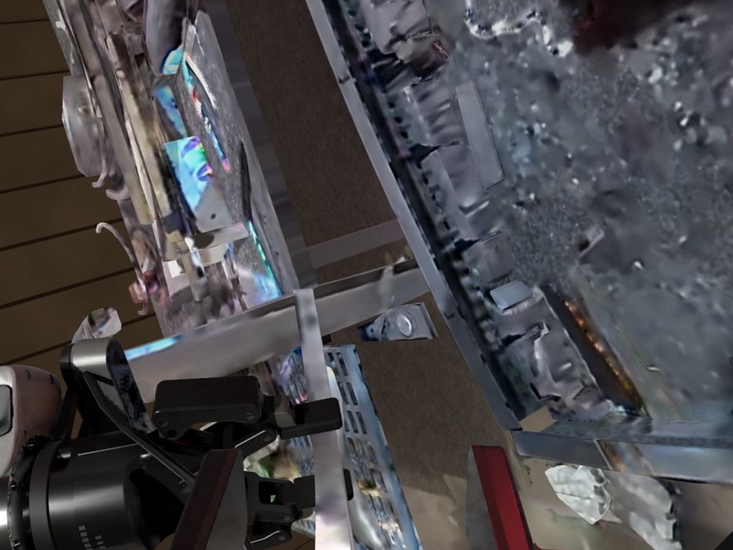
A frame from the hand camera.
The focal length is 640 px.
Q: How far is the surface at (391, 4) from where the picture was taken (centimetres)? A rough figure will do.
A: approx. 73 cm
Q: I'm wondering how far the surface at (391, 4) is from the surface at (377, 514). Answer in centimetres. A rough figure will do.
A: approx. 60 cm
Q: If I drew a straight line from the surface at (408, 3) to the surface at (368, 391), how long would it be (centimetres)? A rough figure will do.
A: approx. 45 cm
